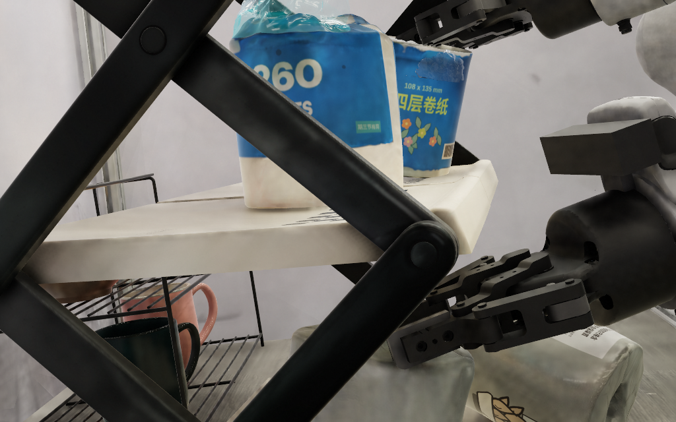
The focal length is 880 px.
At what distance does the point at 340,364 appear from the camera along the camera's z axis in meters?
0.38

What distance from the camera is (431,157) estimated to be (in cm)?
72.9

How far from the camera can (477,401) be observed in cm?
69.5

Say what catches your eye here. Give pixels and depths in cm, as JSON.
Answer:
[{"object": "black wire rack", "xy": [100, 317], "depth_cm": 75.8}]

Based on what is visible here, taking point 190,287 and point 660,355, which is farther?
point 660,355

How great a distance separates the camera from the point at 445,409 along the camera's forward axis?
1.666ft

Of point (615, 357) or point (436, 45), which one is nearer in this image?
point (615, 357)

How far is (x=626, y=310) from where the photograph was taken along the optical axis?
0.51m

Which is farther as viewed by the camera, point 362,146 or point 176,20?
point 362,146

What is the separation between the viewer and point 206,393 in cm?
99.0

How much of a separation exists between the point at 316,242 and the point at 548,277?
155 mm

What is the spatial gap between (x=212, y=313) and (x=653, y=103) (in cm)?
69.1

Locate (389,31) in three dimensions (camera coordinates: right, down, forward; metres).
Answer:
(0.050, -0.176, 0.868)

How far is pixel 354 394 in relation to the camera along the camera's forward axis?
492 mm

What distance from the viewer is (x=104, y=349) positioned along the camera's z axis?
423 millimetres

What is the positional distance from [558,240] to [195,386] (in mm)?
559

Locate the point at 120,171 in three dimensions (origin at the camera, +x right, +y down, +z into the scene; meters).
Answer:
(-0.313, -0.057, 1.271)

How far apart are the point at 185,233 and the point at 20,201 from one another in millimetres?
76
